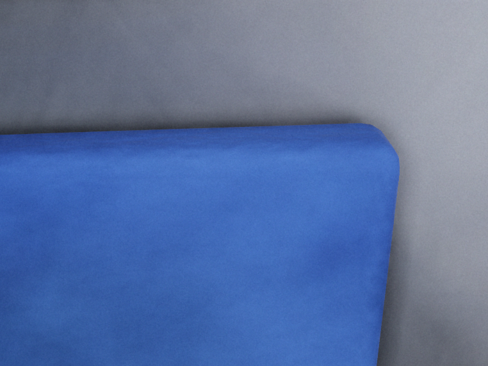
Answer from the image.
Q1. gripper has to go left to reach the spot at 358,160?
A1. no

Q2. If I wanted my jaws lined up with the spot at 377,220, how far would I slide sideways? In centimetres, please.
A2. right 3 cm

